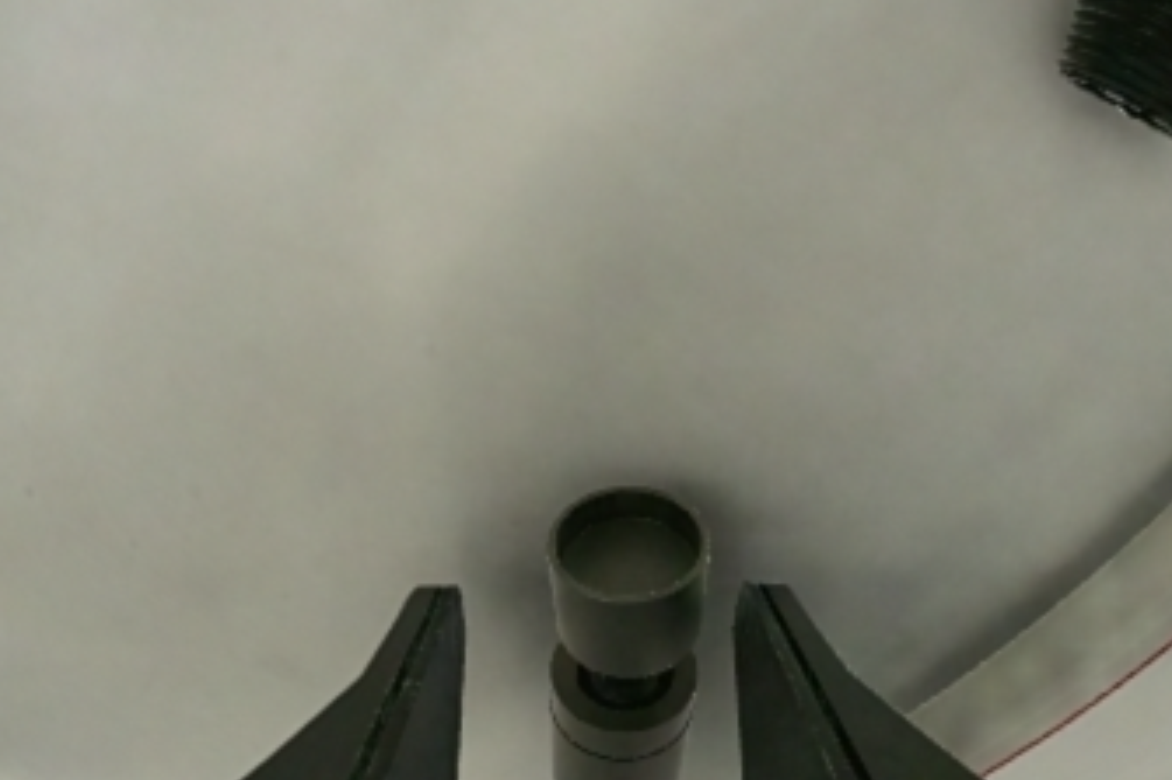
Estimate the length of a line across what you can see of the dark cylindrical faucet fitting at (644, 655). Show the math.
Physical size ≈ 2.6 cm
Opposite edges: (553, 655), (695, 655)
Size in the image = 695 − 553 = 142 px
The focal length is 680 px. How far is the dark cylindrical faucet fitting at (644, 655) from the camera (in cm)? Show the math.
Distance from the camera = focal length × physical size ÷ size in the image = 680 × 2.6 ÷ 142 = 12.5 cm
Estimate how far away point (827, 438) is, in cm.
10.3
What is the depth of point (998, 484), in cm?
10.7
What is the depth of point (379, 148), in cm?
7.6
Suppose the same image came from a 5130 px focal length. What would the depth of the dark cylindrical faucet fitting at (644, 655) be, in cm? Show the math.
Distance from the camera = focal length × physical size ÷ size in the image = 5130 × 2.6 ÷ 142 = 93.9 cm
